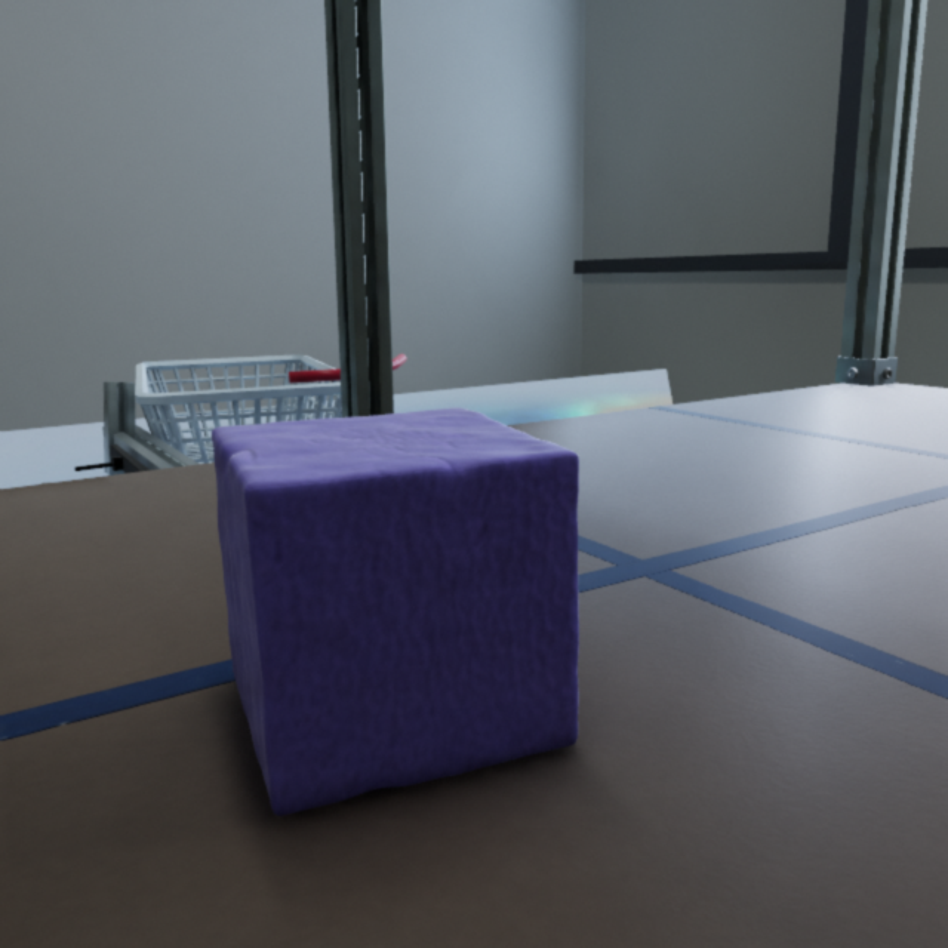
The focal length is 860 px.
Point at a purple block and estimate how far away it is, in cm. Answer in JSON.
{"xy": [424, 676], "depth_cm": 15.5}
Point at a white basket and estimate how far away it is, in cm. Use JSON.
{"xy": [153, 399], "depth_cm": 64.1}
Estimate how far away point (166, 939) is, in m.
0.124
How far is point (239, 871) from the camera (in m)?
0.138
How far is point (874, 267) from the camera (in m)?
0.674
